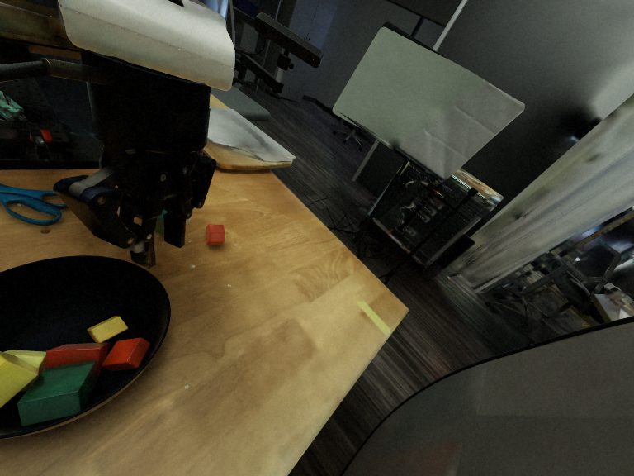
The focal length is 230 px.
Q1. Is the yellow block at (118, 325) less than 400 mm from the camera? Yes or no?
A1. yes

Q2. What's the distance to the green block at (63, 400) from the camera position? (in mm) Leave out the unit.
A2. 205

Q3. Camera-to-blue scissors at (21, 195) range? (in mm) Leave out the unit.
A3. 353

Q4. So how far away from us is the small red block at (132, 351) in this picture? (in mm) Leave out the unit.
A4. 255

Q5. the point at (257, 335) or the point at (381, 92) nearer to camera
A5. point at (257, 335)

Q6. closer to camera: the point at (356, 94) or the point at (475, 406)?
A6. point at (475, 406)

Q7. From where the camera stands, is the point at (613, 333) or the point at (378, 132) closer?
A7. point at (613, 333)

